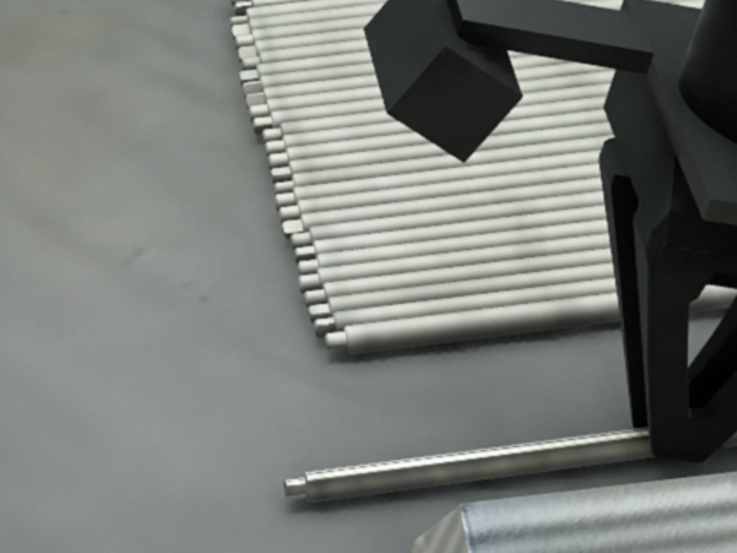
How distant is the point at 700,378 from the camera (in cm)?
89.6

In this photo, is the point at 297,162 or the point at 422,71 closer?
the point at 422,71

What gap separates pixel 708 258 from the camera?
0.84 m

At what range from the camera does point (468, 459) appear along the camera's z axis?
893mm

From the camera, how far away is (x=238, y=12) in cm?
112.6

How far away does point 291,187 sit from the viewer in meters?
1.02

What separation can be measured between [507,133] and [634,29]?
208mm

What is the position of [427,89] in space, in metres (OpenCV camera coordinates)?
(0.014, -0.044, 0.811)

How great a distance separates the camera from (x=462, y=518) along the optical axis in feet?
2.12

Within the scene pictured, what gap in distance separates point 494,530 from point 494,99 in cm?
19.5

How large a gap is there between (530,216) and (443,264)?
34 mm

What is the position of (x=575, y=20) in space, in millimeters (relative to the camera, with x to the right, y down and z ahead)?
(50, -61, 830)

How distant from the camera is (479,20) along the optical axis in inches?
32.15

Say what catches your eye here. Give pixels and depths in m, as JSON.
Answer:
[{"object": "steel rod", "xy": [543, 456], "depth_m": 0.894}]

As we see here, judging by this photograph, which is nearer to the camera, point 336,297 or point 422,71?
point 422,71

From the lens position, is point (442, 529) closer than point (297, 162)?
Yes

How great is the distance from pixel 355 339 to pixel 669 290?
0.422 ft

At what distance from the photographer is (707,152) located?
82.1 cm
